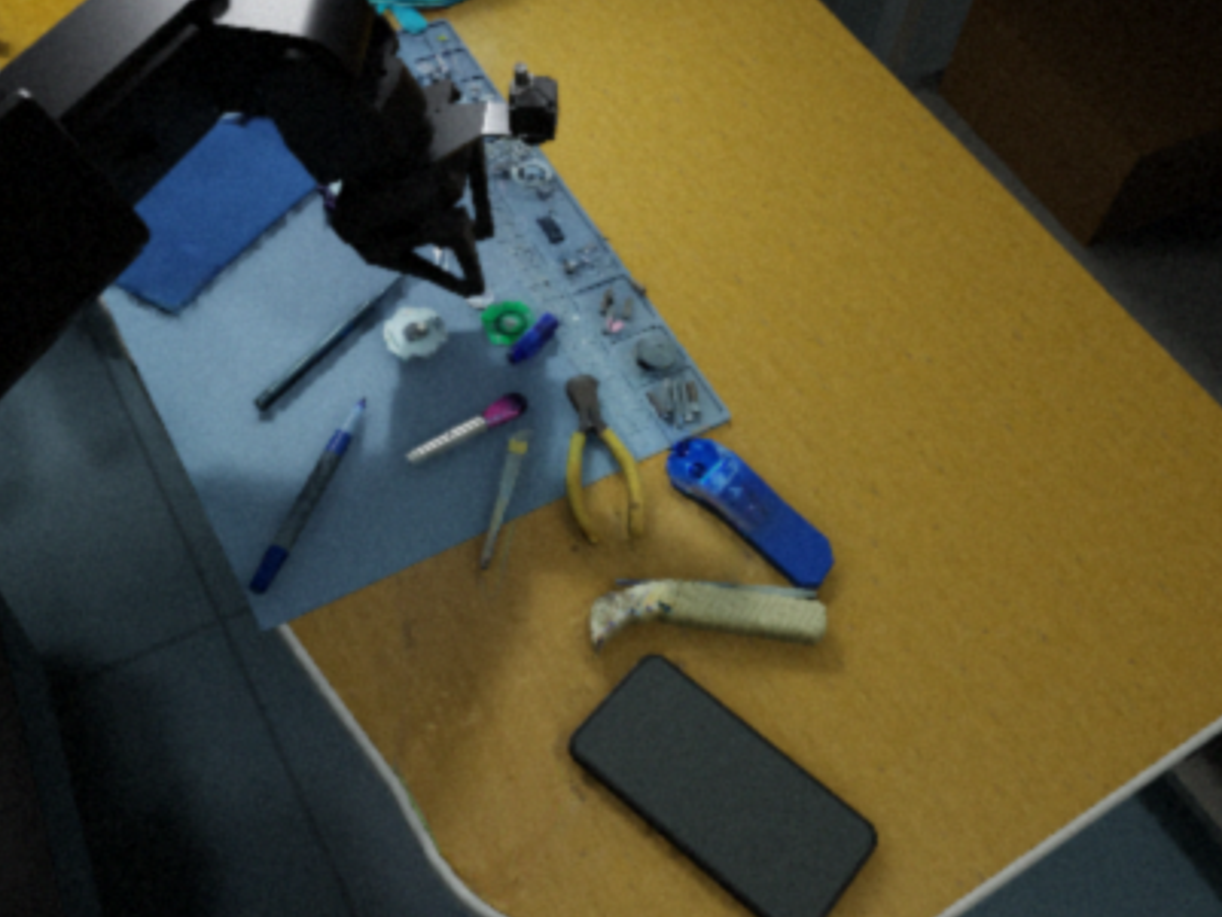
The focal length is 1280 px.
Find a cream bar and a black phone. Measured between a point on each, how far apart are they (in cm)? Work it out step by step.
Cream bar: at (796, 629), depth ≈ 72.7 cm
Black phone: at (784, 869), depth ≈ 65.6 cm
Offset across the image ≈ 11.4 cm
Depth offset = 72.7 - 65.6 = 7.1 cm
Distance = √(offset across the image² + depth offset²) = √(11.4² + 7.1²) = 13.4 cm
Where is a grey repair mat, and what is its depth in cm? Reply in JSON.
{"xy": [260, 488], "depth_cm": 75.1}
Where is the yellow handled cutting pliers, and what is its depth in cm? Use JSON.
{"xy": [595, 424], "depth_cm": 79.3}
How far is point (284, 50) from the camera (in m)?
0.635
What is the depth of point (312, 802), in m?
1.506
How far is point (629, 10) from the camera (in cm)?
103.9
